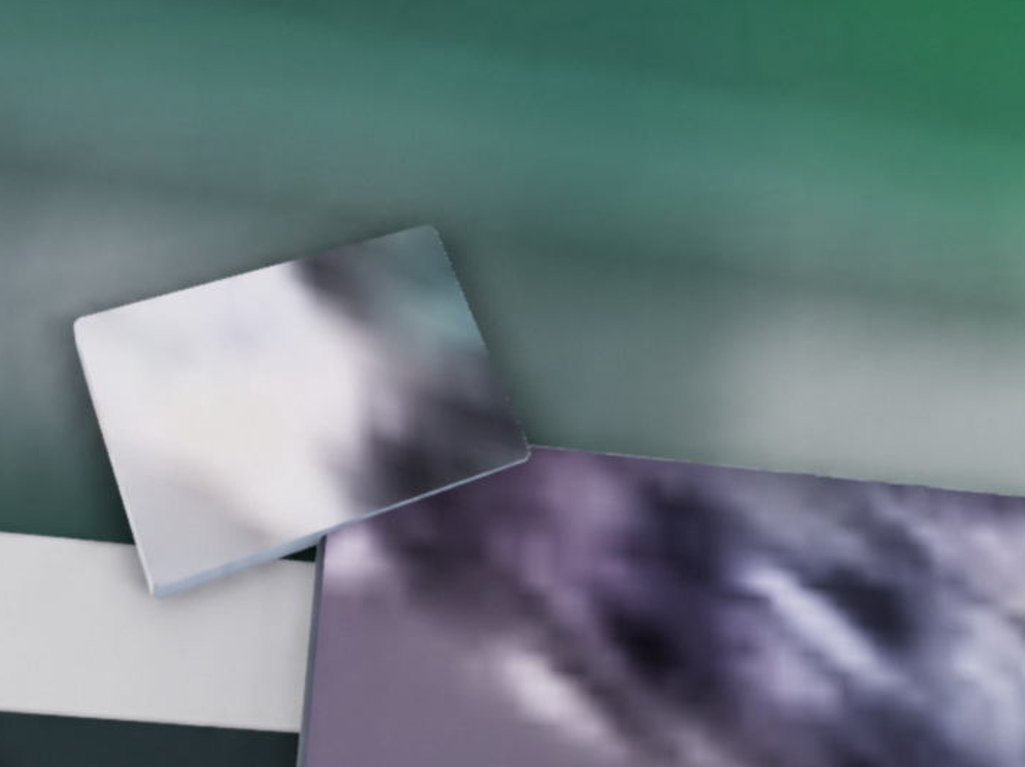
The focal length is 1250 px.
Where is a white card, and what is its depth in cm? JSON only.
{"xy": [214, 373], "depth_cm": 37.2}
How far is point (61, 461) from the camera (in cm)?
37.6
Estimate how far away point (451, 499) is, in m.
0.37
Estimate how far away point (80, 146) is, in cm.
41.5
